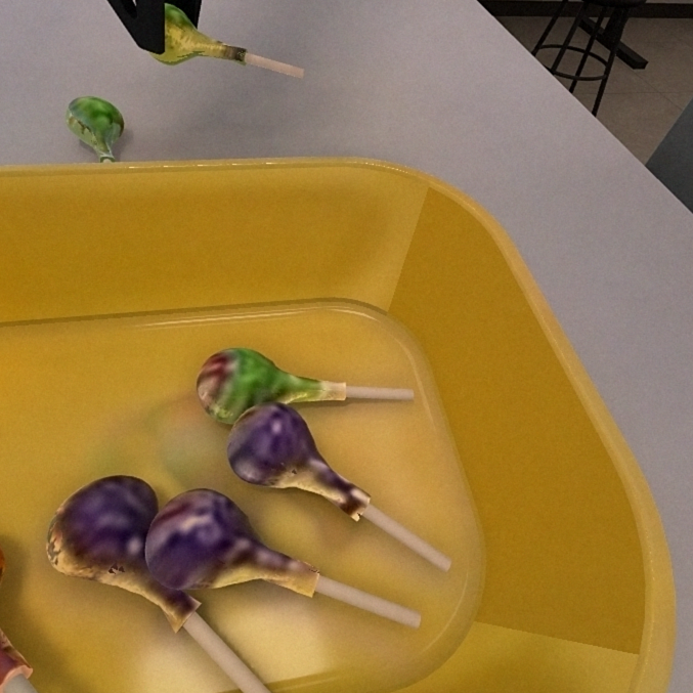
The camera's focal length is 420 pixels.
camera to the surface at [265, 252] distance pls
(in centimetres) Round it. 17 centimeters
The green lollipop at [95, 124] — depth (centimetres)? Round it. 24 centimeters
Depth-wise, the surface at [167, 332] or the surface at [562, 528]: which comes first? the surface at [562, 528]
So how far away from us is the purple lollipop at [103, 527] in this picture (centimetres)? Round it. 12 centimeters
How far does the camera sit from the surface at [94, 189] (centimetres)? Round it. 14 centimeters
